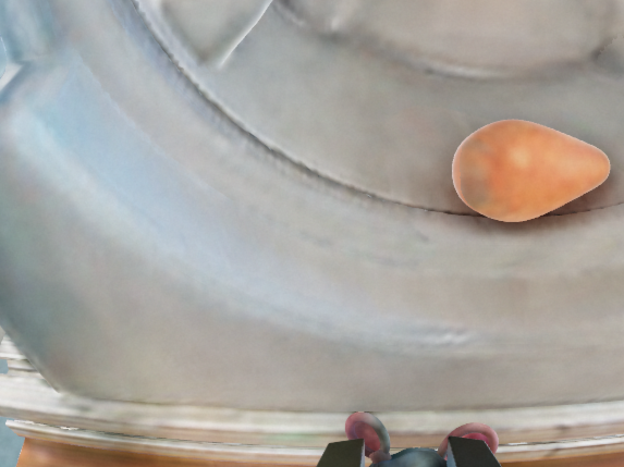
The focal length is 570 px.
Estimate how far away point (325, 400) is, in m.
0.19
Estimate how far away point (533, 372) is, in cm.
18.2
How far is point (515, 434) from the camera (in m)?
0.20
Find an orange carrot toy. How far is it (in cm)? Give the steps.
Location: (504, 157)
Endpoints: (504, 119), (550, 210)
Span in the image = √((550 − 504)² + (210 − 119)²) = 102 px
True span ≈ 3.1 cm
Distance from the camera = focal length × true span / span in the image = 570 × 3.1 / 102 = 17.3 cm
